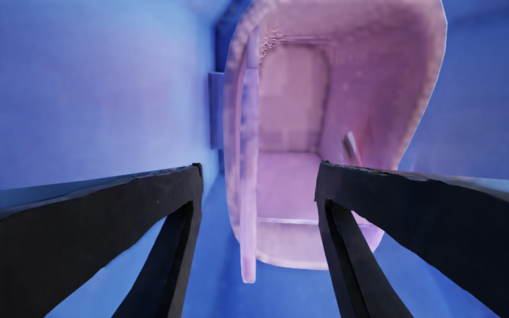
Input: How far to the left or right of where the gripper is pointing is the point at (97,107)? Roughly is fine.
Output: Left 3in.
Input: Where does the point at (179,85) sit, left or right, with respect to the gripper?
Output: Left.
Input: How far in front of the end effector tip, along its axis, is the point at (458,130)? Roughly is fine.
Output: 5in.
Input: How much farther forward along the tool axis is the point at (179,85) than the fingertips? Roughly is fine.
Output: 4in.
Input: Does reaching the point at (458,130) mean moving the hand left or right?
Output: Right.
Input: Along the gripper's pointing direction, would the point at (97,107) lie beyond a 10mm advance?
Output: Yes.
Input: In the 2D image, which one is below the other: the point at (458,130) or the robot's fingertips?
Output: The robot's fingertips.
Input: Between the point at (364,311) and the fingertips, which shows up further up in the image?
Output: The fingertips.
